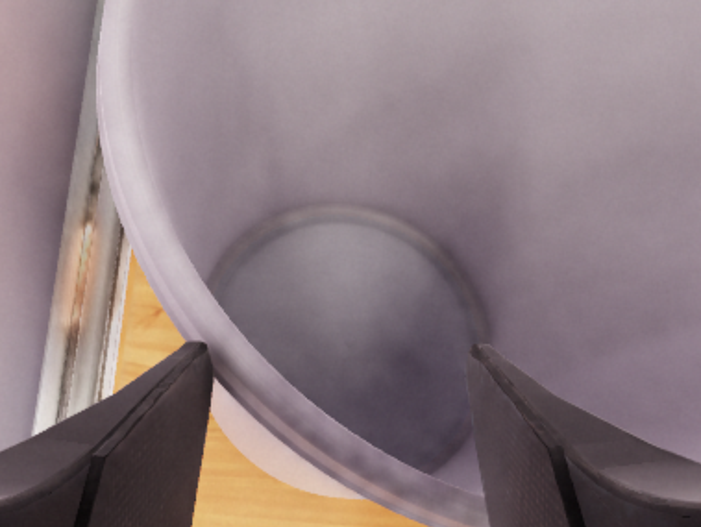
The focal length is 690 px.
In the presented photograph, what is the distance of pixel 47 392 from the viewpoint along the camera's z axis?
0.49m

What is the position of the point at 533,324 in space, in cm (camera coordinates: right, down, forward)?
(11.0, 3.7, 41.1)

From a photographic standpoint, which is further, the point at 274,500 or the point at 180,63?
the point at 274,500

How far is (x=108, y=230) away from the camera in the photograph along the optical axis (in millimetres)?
526

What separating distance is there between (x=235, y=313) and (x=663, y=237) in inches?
9.73

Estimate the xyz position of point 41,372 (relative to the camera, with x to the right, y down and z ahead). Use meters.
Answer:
(-0.224, 0.080, 0.498)

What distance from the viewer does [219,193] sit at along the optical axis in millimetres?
364

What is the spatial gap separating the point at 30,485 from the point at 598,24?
0.30 metres

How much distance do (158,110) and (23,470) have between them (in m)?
0.16

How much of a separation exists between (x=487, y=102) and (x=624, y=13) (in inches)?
3.38

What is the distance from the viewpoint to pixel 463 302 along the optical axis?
471 millimetres

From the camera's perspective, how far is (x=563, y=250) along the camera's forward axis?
0.38 m

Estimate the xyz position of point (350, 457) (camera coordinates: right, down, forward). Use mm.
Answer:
(0, 42, 144)

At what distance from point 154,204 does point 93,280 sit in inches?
15.38

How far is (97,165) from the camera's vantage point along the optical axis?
1.796 feet

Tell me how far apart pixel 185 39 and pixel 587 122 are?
0.20 m

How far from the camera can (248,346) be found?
148 mm

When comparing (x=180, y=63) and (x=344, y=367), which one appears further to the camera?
(x=344, y=367)

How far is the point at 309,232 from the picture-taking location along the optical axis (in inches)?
18.16

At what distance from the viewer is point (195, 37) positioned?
24.4cm
